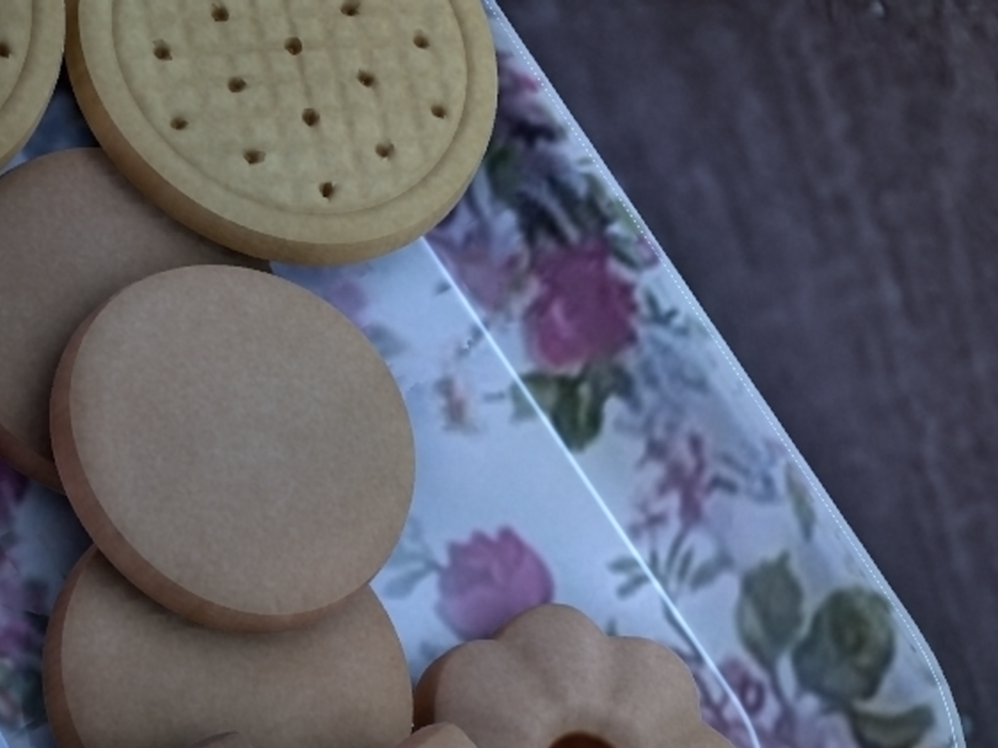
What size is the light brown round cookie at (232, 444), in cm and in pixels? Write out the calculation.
Actual size ≈ 4.3 cm
Edge pixels: (96, 307), (370, 582)
Size in the image = sqrt((370 - 96)^2 + (582 - 307)^2) = 388 px
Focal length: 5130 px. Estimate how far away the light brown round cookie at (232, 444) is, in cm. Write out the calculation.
Depth = focal length * actual size / size in the image = 5130 * 4.3 / 388 = 56.9 cm
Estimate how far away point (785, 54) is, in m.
0.641
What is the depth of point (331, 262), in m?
0.580
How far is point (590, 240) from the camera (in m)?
0.601
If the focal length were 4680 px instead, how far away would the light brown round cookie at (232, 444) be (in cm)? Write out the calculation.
Depth = focal length * actual size / size in the image = 4680 * 4.3 / 388 = 51.9 cm
